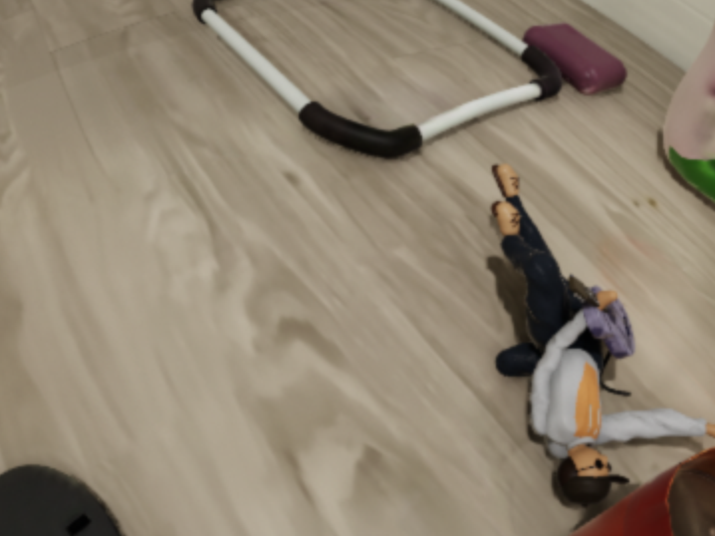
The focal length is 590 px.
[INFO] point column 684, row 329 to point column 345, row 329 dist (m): 0.247
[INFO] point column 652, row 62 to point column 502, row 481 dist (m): 0.601
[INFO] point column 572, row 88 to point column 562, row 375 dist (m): 0.393
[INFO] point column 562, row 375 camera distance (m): 0.297
